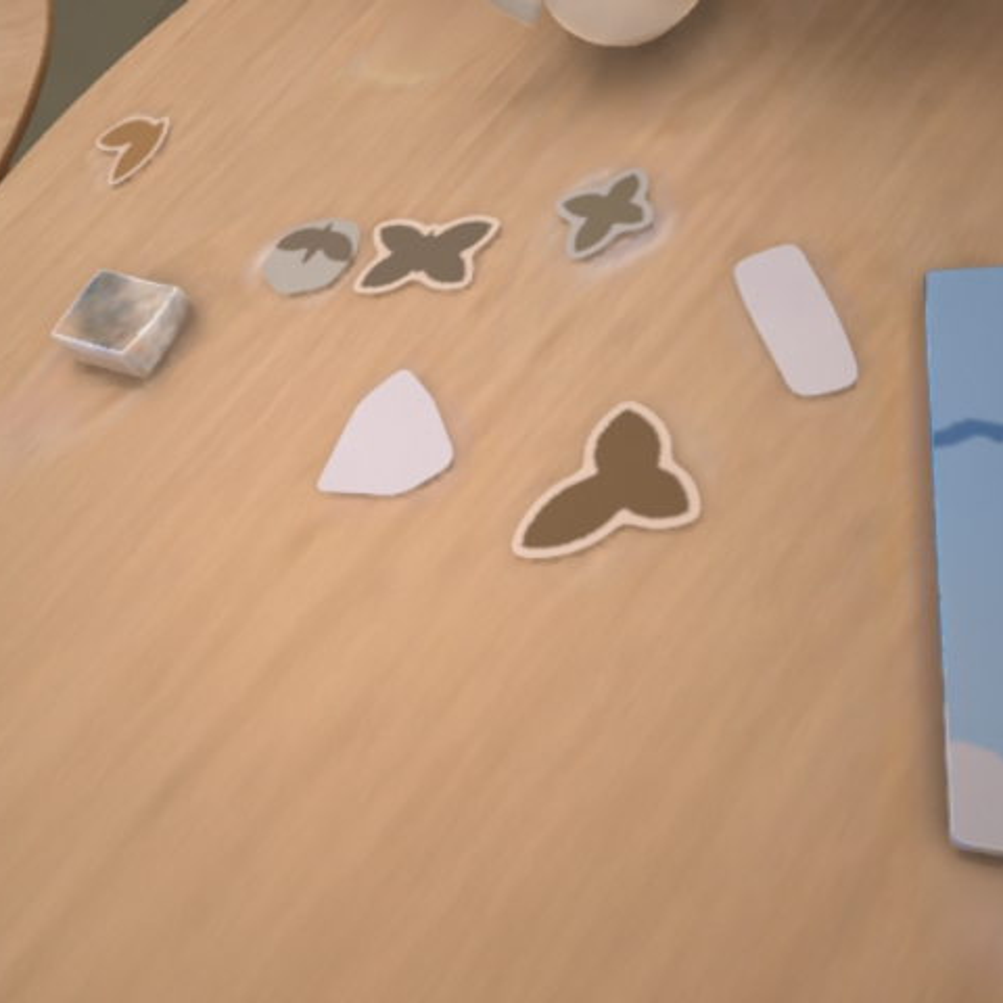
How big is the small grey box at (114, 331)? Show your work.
Actual size ≈ 5.3 cm
Edges: (94, 363), (148, 282)
Size in pixels = √((148 − 94)² + (363 − 282)²) = 97 px
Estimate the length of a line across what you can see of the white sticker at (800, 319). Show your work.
Actual size ≈ 2.8 cm
Edges: (762, 339), (831, 305)
Size in pixels = √((831 − 762)² + (339 − 305)²) = 77 px
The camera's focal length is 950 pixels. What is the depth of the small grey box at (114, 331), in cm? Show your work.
Distance from the camera = focal length × actual size ÷ size in pixels = 950 × 5.3 ÷ 97 = 51.9 cm
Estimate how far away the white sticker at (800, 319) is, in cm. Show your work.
Distance from the camera = focal length × actual size ÷ size in pixels = 950 × 2.8 ÷ 77 = 34.5 cm
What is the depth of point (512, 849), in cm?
30.8
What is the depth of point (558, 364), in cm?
39.8
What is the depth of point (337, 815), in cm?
33.7
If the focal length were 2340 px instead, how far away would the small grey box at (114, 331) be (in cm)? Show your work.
Distance from the camera = focal length × actual size ÷ size in pixels = 2340 × 5.3 ÷ 97 = 127.9 cm
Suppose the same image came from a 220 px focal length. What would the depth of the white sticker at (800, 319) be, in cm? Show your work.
Distance from the camera = focal length × actual size ÷ size in pixels = 220 × 2.8 ÷ 77 = 8.0 cm
